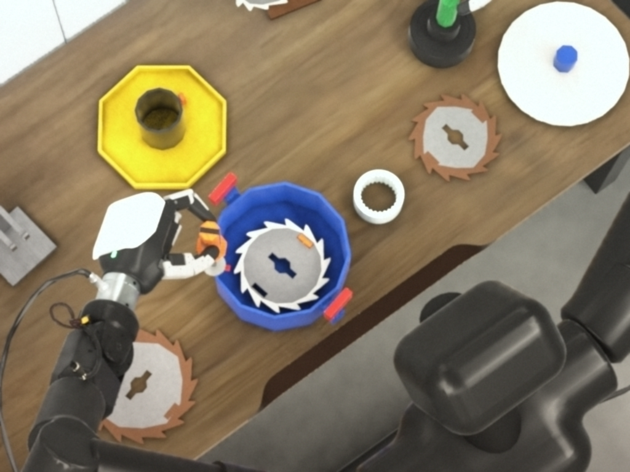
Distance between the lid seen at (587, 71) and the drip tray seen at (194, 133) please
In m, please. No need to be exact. 0.6 metres
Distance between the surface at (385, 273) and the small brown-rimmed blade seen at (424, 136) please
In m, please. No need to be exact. 0.2 metres
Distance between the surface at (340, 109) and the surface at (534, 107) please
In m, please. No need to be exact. 0.3 metres
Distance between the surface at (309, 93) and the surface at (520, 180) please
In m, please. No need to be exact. 0.3 metres
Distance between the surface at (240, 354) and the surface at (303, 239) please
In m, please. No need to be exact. 0.2 metres
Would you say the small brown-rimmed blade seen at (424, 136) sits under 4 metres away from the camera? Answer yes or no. Yes
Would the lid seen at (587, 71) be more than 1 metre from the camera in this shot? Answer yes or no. Yes
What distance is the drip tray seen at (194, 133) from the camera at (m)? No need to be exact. 2.4 metres
